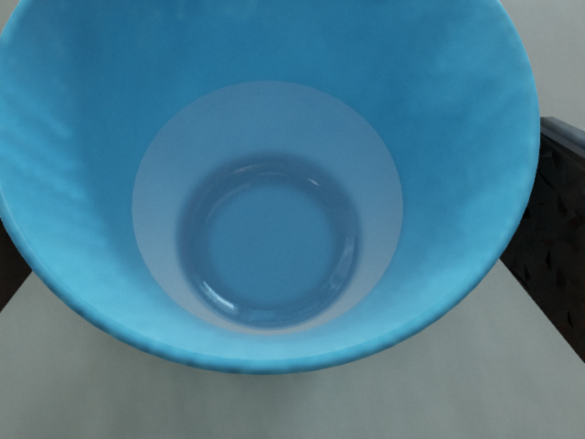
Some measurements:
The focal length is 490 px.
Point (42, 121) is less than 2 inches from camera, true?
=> nope
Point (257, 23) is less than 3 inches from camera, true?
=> nope
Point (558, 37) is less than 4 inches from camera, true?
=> nope
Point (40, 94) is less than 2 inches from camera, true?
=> nope
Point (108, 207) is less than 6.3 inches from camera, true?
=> yep
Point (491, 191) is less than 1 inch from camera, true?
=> nope
